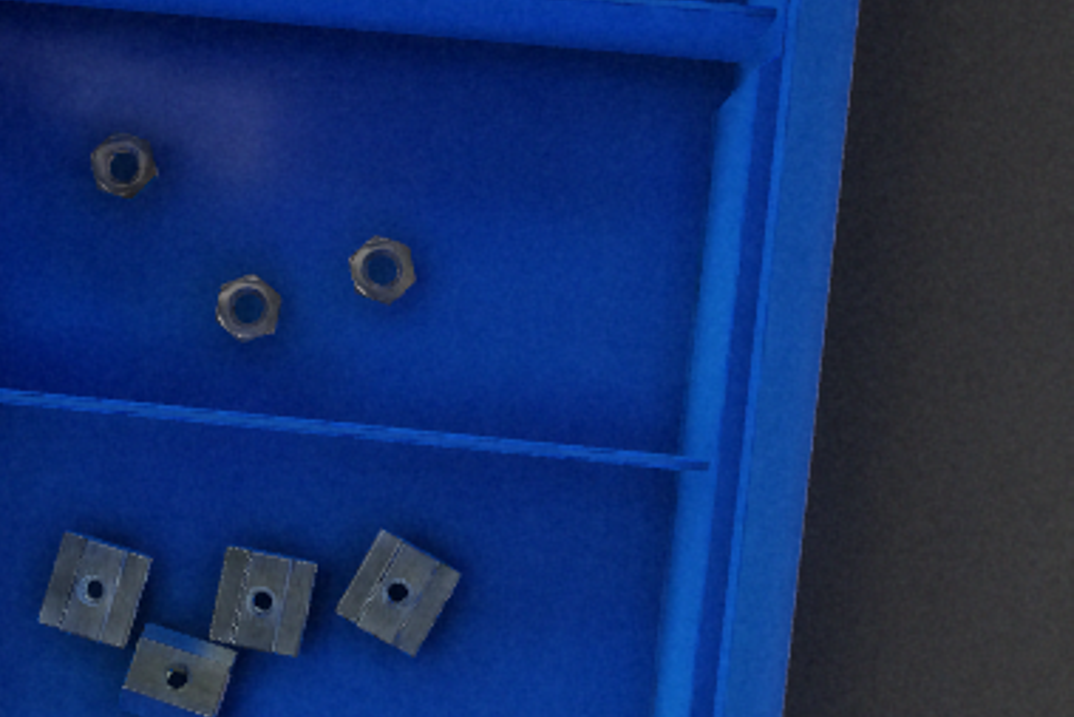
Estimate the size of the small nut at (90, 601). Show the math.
Real size ≈ 2.0 cm
Endpoints: (80, 637), (109, 541)
Apparent size = √((109 - 80)² + (637 - 541)²) = 100 px
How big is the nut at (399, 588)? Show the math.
Real size ≈ 2.0 cm
Endpoints: (374, 634), (422, 549)
Apparent size = √((422 - 374)² + (634 - 549)²) = 98 px
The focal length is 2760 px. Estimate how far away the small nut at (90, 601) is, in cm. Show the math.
Depth = focal length × real size / apparent size = 2760 × 2.0 / 100 = 55.2 cm
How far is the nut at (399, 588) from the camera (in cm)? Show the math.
Depth = focal length × real size / apparent size = 2760 × 2.0 / 98 = 56.3 cm
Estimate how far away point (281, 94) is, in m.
0.56
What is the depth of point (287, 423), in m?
0.51
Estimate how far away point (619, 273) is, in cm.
56.1
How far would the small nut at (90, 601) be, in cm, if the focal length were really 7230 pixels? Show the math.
Depth = focal length × real size / apparent size = 7230 × 2.0 / 100 = 144.6 cm
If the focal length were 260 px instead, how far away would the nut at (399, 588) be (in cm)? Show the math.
Depth = focal length × real size / apparent size = 260 × 2.0 / 98 = 5.3 cm
